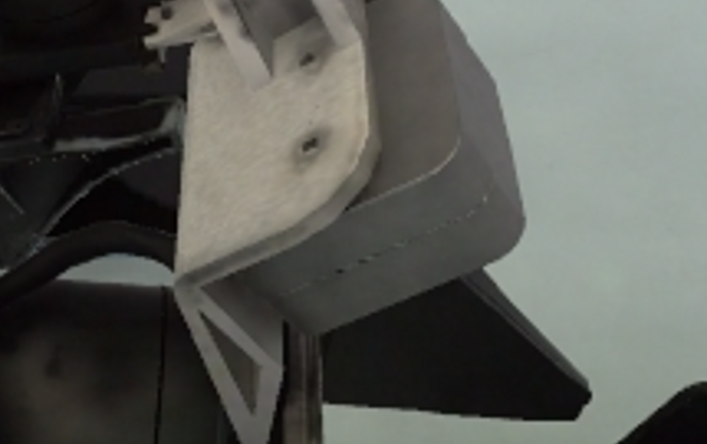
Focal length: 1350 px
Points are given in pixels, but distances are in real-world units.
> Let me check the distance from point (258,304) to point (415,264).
Around 2.6 centimeters, point to point.
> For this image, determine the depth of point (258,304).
I'd say 20.7 centimeters.
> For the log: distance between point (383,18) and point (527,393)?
Straight line: 16.3 centimeters.
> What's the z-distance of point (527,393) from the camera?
Looks like 34.8 centimeters.
